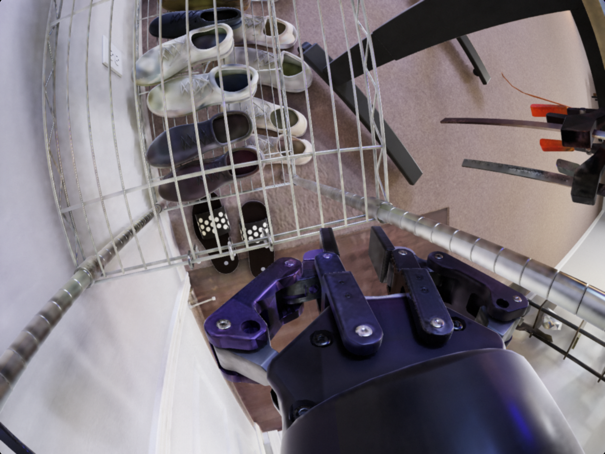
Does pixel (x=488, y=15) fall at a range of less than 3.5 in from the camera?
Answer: No
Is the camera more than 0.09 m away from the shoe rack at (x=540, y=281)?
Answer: Yes
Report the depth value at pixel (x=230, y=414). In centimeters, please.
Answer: 80.6 cm
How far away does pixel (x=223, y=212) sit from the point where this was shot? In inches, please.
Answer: 31.4 in
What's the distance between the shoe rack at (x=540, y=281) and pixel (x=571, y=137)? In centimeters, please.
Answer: 21.5 cm
